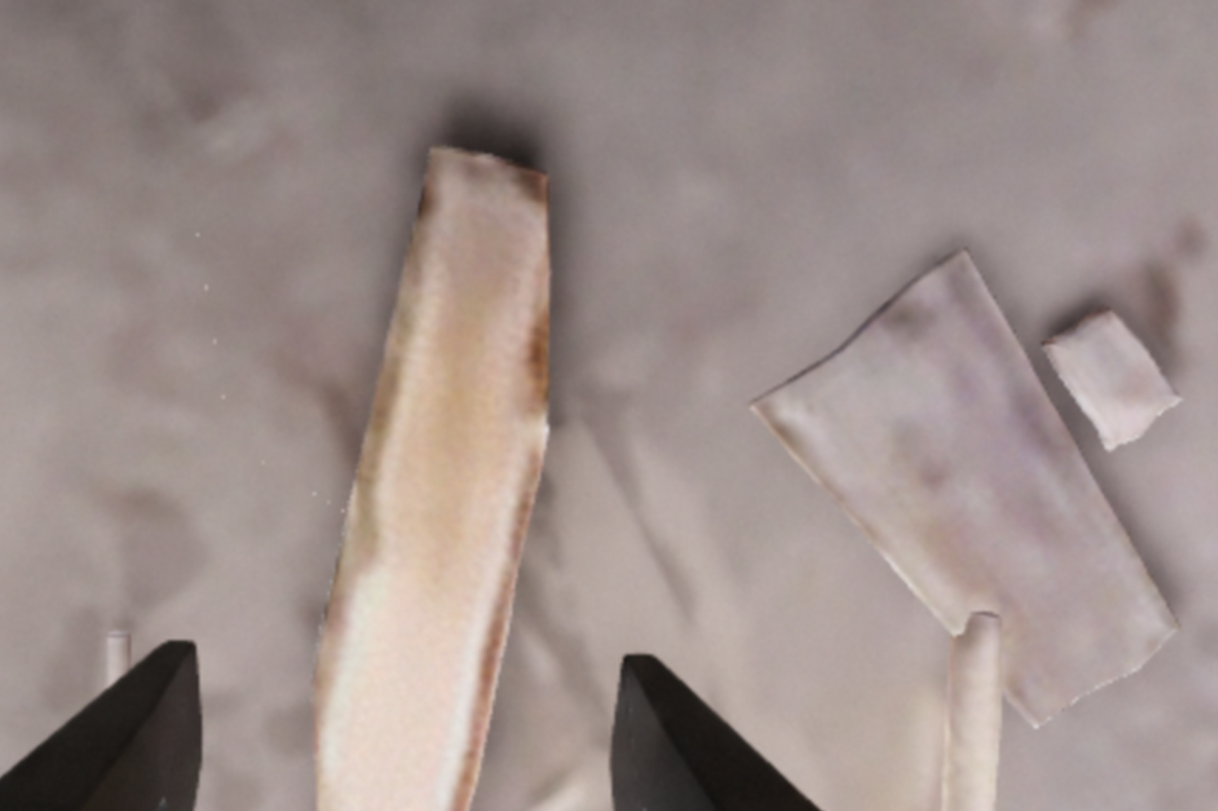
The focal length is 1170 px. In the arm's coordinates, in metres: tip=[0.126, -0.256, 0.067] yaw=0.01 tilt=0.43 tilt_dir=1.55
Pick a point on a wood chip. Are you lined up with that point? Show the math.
Wood chip: pixel (1071, 581)
Where the gripper would land: (406, 610)
Gap right in the picture ≈ 0.087 m
Gap up in the picture ≈ 0.005 m
Picture right, in the arm's axes = (cos(yaw), sin(yaw)) = (cos(0.01), sin(0.01)) = (1.000, 0.010)
Picture up, in the arm's axes = (-sin(yaw), cos(yaw)) = (-0.010, 1.000)
Move = gap right * picture right + gap up * picture up = 0.087 * (1.000, 0.010) + 0.005 * (-0.010, 1.000) = (0.087, 0.006) m
Goal = tip + move = (0.126, -0.256) + (0.087, 0.006) = (0.213, -0.250) m
Distance to move = sqrt(0.087^2 + 0.006^2) = 0.087 m
Lined up (within 0.02 m)? 0.087 >= 0.02, so no
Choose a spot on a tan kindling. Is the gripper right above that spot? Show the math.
Tan kindling: pixel (476, 223)
Where the gripper would land: (406, 610)
Gap right in the picture ≈ 0.007 m
Gap up in the picture ≈ 0.049 m
Picture right, in the arm's axes = (cos(yaw), sin(yaw)) = (cos(0.01), sin(0.01)) = (1.000, 0.010)
Picture up, in the arm's axes = (-sin(yaw), cos(yaw)) = (-0.010, 1.000)
Move = gap right * picture right + gap up * picture up = 0.007 * (1.000, 0.010) + 0.049 * (-0.010, 1.000) = (0.007, 0.049) m
Goal = tip + move = (0.126, -0.256) + (0.007, 0.049) = (0.133, -0.207) m
Distance to move = sqrt(0.007^2 + 0.049^2) = 0.049 m
Lined up (within 0.02 m)? 0.049 >= 0.02, so no
